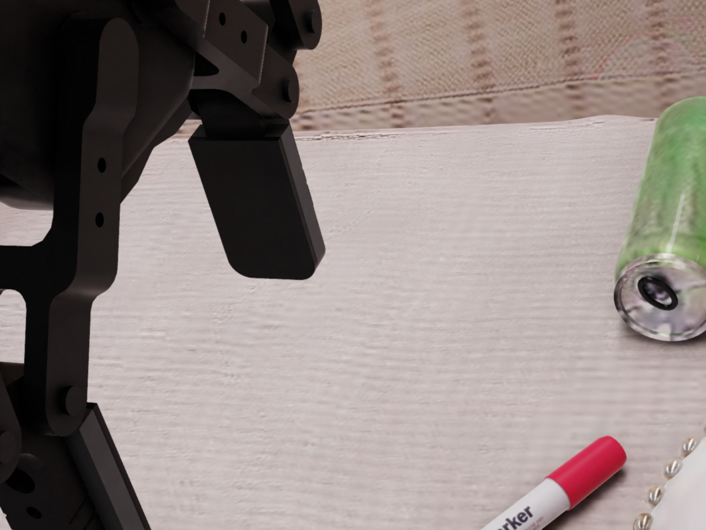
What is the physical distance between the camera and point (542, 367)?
76.3 centimetres

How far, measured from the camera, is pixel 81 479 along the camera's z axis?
0.872 ft

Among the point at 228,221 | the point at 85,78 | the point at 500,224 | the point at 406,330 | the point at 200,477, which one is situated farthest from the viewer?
the point at 500,224

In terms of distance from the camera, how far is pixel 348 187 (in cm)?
93.2

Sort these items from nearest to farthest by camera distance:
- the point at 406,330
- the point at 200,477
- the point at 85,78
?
the point at 85,78 < the point at 200,477 < the point at 406,330

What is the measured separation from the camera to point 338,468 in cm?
73.9

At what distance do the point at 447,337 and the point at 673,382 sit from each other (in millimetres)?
125

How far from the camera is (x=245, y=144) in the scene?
325 millimetres

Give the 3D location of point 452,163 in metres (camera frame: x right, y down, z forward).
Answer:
(0.061, -0.062, 0.931)

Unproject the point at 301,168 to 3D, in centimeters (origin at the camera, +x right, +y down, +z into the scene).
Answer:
(-1.1, -2.1, 33.2)

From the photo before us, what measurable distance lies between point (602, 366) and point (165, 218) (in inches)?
12.66

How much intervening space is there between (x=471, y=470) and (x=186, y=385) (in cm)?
17.9

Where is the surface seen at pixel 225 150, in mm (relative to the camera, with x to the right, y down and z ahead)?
(-28, -25, 328)

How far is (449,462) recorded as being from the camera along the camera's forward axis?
72.5 centimetres

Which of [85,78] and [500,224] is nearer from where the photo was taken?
[85,78]

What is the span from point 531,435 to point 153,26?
0.485m

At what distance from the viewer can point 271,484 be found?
0.734m

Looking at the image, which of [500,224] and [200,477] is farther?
[500,224]

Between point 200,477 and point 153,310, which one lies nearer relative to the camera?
point 200,477

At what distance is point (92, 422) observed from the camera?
10.28 inches

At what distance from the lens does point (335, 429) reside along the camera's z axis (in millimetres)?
762

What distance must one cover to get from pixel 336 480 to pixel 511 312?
0.140 meters

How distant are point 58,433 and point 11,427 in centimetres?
1.3
